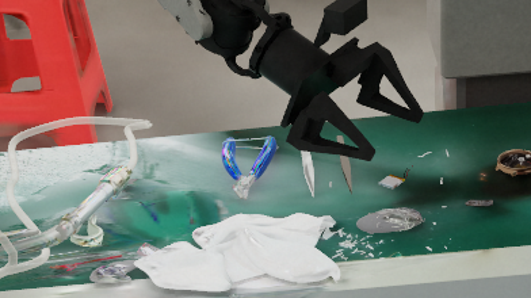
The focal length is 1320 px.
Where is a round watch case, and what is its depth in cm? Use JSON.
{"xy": [523, 159], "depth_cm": 142.3}
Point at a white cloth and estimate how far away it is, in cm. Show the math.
Position in the image: (266, 245)
Edge pixels: (134, 261), (315, 244)
Size in pixels = √((315 - 134)² + (261 - 244)²) = 182 px
Actual size ≈ 18.2 cm
Distance from the camera = focal length · actual size / size in pixels = 1320 · 18.2 / 182 = 132.0 cm
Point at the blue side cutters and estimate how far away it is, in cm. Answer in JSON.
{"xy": [239, 176], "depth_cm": 143.4}
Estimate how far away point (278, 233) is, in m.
1.334
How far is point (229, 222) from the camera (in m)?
1.350
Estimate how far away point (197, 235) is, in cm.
134.6
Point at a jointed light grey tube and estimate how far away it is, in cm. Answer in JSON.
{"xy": [41, 240], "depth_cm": 133.7}
